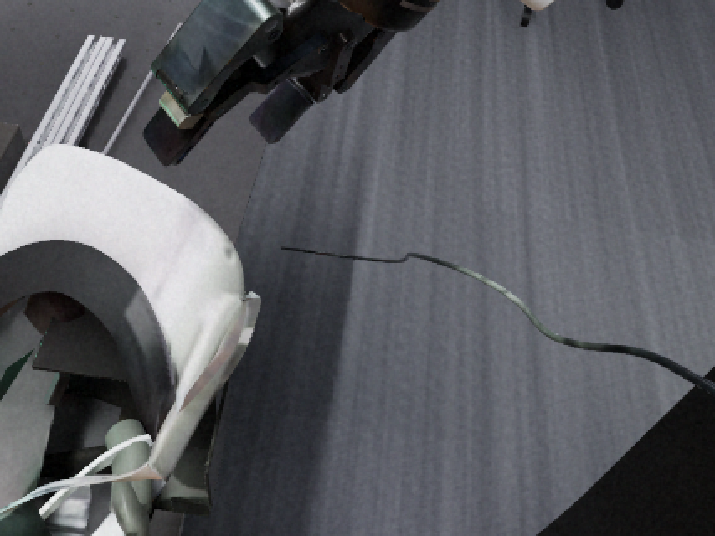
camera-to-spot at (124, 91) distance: 75.9 cm
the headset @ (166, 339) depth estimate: 41.6 cm
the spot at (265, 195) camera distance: 182.7 cm
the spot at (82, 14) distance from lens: 82.9 cm
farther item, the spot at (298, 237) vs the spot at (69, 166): The spot at (298, 237)
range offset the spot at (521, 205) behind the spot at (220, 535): 59.2 cm
